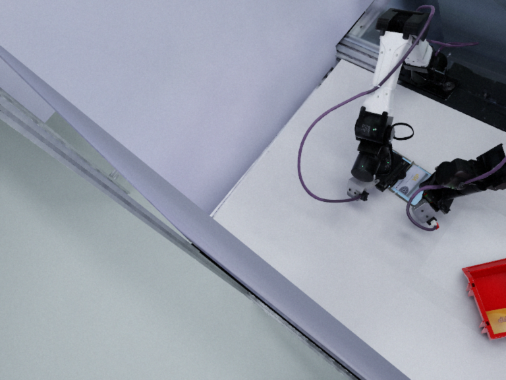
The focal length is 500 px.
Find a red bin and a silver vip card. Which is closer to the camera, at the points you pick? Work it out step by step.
Red bin: pixel (493, 291), depth ≈ 120.5 cm
Silver vip card: pixel (414, 179), depth ≈ 136.3 cm
Comparison: 120.5 < 136.3
Closer: red bin
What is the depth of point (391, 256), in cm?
131.2
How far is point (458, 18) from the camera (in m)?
1.550
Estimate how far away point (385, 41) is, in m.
1.103
